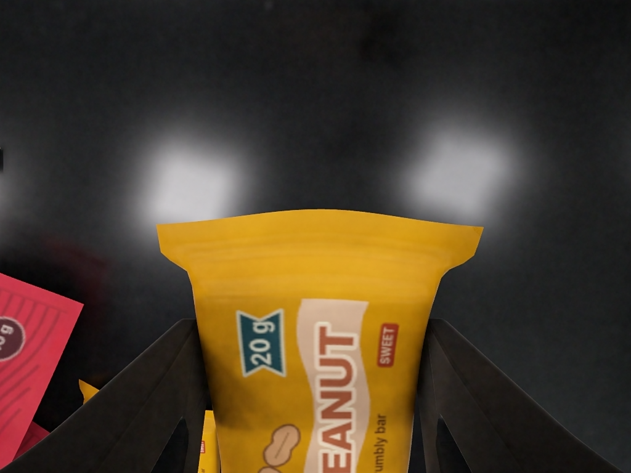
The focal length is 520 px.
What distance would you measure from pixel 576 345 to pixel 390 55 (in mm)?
139

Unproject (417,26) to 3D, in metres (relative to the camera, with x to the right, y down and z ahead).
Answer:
(0.030, -0.061, 0.150)

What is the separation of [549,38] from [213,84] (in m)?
0.101

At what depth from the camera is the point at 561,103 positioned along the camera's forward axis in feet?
0.528

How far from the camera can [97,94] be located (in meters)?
0.160

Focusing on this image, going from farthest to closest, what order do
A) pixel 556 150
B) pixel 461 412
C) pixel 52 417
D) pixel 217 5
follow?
pixel 52 417 → pixel 556 150 → pixel 217 5 → pixel 461 412

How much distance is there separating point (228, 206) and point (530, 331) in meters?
0.128

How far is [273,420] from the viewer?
0.083 m

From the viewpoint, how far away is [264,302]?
7.1 cm

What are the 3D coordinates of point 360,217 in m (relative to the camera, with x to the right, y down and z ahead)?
(0.006, -0.003, 0.069)

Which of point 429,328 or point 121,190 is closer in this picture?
point 429,328

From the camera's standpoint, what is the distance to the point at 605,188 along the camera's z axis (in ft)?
0.574

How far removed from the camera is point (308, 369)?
77mm

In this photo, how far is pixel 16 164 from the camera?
172 mm

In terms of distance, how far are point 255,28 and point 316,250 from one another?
10.3cm

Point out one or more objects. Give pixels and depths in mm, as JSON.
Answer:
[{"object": "yellow snack packet", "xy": [325, 351], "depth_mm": 75}]

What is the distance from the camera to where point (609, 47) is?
0.153 metres

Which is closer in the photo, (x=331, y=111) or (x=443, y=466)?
(x=443, y=466)
